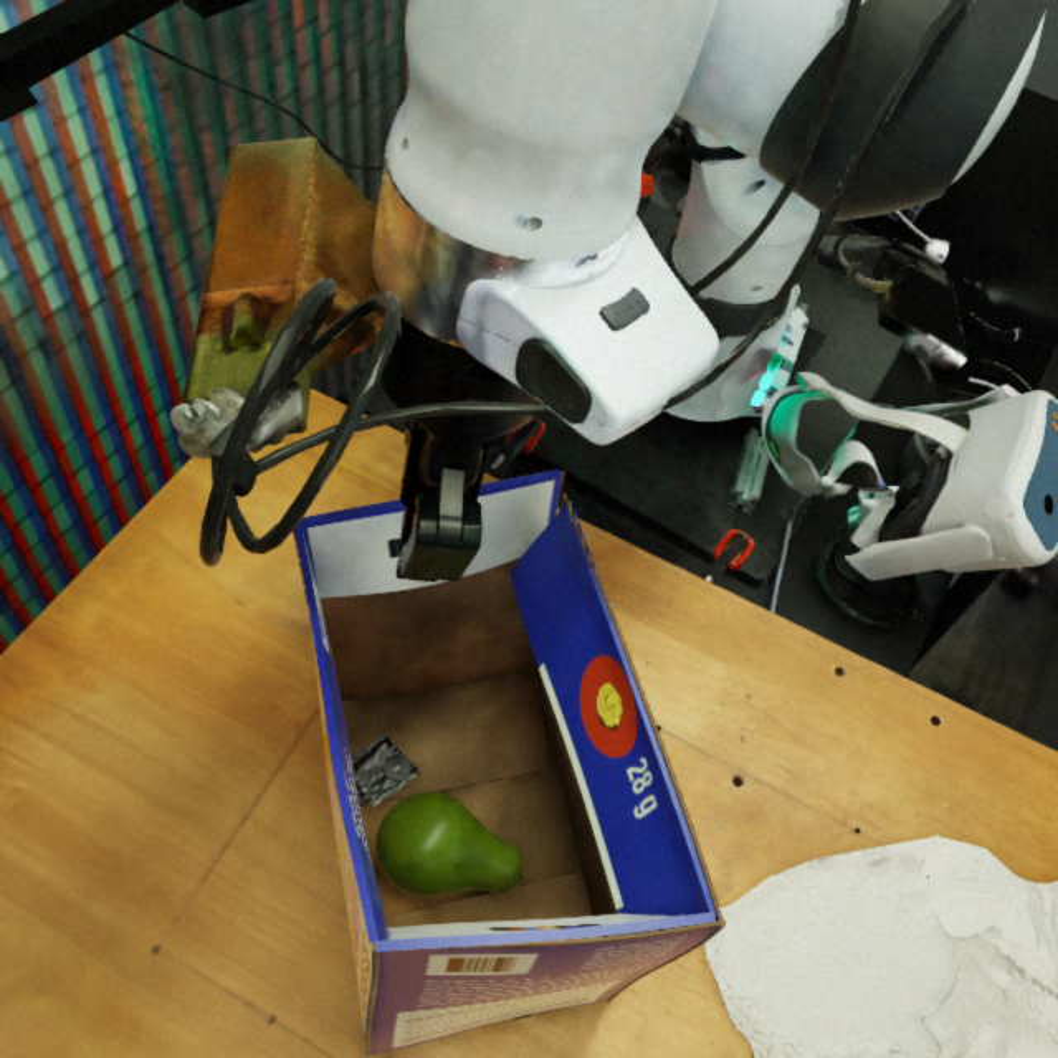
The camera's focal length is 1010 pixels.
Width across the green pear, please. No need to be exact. 6 centimeters
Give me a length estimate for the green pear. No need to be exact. 9 centimeters
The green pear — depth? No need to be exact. 63 centimeters
